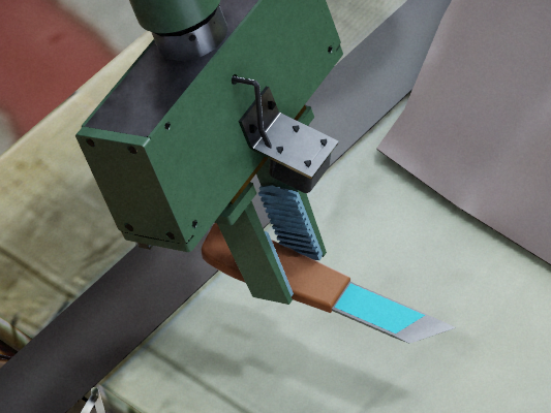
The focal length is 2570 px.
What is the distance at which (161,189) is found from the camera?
4.004 feet

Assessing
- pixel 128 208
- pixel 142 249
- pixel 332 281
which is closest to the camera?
pixel 128 208

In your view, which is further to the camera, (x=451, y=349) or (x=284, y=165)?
(x=451, y=349)

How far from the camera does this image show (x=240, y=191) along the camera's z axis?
50.36 inches

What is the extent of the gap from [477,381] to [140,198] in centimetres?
24.6

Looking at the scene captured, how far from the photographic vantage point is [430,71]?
1520 mm

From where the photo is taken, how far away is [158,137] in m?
1.211

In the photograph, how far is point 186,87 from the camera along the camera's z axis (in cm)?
122.8

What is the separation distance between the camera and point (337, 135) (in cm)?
149.7

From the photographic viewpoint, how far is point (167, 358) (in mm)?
1397

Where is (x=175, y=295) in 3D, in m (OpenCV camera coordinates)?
(-0.056, 0.050, 1.422)

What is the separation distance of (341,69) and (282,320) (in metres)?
0.192

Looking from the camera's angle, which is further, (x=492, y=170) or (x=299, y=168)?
(x=492, y=170)

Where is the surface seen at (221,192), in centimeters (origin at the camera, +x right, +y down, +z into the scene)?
(-2.6, -0.7, 126.0)

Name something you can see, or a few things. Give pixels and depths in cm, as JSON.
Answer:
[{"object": "brown-handled knife", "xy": [374, 313], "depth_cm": 133.9}]

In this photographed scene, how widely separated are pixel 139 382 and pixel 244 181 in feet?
0.547

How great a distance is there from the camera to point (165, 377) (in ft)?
4.556

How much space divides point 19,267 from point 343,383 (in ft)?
0.657
